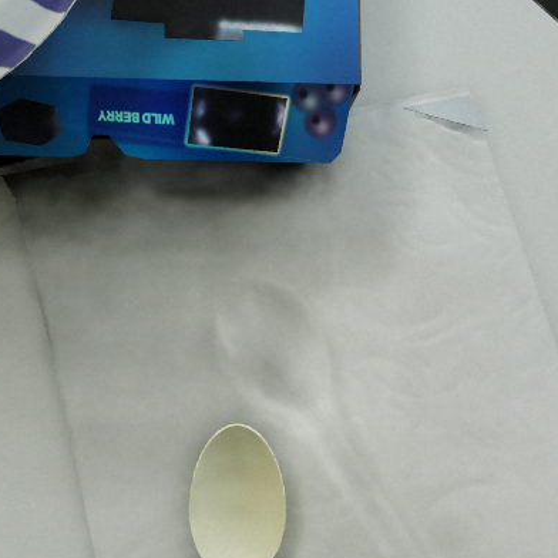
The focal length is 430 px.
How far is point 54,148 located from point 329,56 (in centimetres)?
8.9

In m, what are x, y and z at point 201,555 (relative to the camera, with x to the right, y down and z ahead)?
(-0.026, 0.092, 0.143)

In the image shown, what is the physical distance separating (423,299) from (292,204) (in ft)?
0.20

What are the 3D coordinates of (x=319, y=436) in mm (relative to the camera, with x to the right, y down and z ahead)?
(14, 57, 157)

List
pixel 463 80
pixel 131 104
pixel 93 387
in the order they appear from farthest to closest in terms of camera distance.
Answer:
pixel 463 80, pixel 93 387, pixel 131 104

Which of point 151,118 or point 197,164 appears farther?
point 197,164

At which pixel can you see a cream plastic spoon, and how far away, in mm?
(242,517), 151 mm

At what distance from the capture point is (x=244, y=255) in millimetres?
162

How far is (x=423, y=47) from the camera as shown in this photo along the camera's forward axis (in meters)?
0.18

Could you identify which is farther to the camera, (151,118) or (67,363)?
(67,363)

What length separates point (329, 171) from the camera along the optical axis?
168 mm

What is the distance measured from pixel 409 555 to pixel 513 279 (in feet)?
0.35

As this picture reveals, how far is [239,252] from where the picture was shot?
0.532 feet

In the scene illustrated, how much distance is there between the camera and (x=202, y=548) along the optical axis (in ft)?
0.47

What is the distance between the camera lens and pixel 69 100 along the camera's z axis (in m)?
0.12

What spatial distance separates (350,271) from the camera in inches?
6.48

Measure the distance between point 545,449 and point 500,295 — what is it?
57mm

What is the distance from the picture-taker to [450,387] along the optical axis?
0.534ft
